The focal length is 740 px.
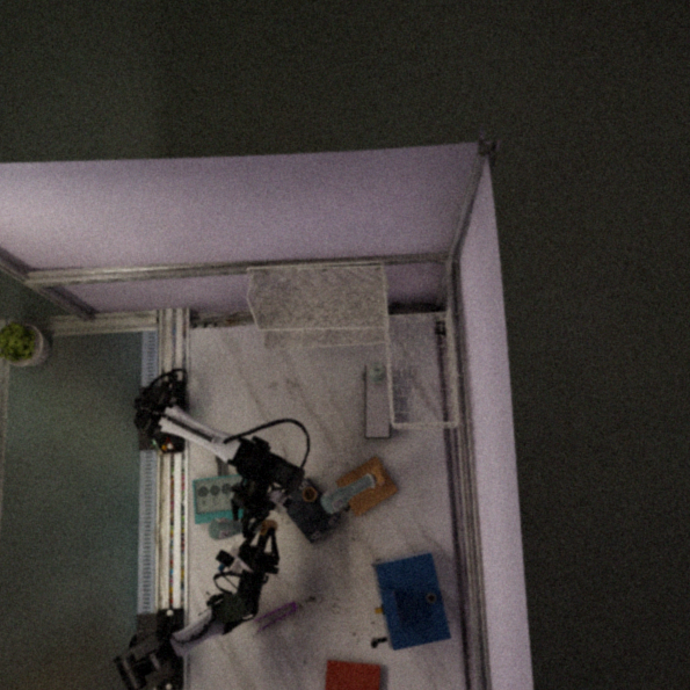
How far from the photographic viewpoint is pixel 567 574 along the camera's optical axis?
8.652ft

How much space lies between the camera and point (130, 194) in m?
1.36

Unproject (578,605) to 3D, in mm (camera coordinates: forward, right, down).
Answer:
(2613, 820, 918)

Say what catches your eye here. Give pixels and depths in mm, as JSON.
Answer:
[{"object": "potted plant", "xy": [22, 346], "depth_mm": 2004}, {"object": "furnace", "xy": [414, 579], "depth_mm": 1789}, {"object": "flask", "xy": [331, 503], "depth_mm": 1685}]

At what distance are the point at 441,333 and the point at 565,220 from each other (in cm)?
106.9

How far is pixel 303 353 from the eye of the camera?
208.7cm

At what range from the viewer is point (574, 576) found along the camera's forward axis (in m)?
2.63

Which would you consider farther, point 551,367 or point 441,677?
point 551,367

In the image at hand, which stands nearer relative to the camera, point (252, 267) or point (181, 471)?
point (252, 267)

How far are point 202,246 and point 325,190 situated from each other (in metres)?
0.39

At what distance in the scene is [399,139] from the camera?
3041 millimetres

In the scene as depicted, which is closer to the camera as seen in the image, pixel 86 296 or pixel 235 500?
pixel 235 500

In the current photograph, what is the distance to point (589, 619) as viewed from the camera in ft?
8.53

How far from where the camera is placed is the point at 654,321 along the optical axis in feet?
9.24

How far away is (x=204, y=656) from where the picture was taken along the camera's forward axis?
192.6 centimetres

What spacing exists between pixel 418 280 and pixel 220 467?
0.73 metres

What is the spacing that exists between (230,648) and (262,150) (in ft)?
6.44

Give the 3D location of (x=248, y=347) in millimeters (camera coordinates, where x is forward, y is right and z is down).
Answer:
(2100, -273, 7)
